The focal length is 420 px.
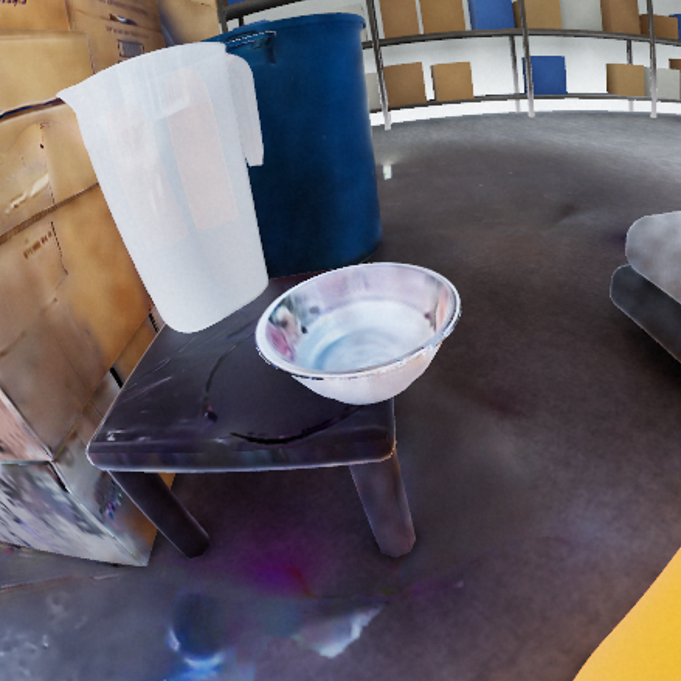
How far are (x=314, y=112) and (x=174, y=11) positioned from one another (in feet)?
1.785

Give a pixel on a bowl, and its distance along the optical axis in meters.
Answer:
(369, 323), 0.362 meters

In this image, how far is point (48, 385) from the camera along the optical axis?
1.084ft

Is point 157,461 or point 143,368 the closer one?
point 157,461

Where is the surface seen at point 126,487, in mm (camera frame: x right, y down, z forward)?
(-200, 137, 344)

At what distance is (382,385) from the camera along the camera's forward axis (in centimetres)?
26.4

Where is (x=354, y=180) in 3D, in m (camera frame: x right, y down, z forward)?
(0.024, -0.328, 0.829)

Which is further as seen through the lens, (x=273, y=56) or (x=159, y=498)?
(x=273, y=56)

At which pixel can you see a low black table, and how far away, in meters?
(146,427), 0.329 meters

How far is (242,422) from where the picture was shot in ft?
1.026

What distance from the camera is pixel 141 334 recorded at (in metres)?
0.507

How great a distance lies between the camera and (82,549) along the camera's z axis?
40.7 cm

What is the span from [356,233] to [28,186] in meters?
0.678

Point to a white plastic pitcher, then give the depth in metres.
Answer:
(177, 190), 0.350 metres

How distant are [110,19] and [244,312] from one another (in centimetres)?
49.0

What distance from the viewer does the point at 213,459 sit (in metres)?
0.299

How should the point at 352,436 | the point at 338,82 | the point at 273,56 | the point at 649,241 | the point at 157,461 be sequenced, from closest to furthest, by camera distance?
the point at 352,436
the point at 157,461
the point at 649,241
the point at 273,56
the point at 338,82

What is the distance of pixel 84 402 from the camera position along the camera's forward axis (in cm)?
37.7

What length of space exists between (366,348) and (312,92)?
0.577 metres

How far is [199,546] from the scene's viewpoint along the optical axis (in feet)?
1.364
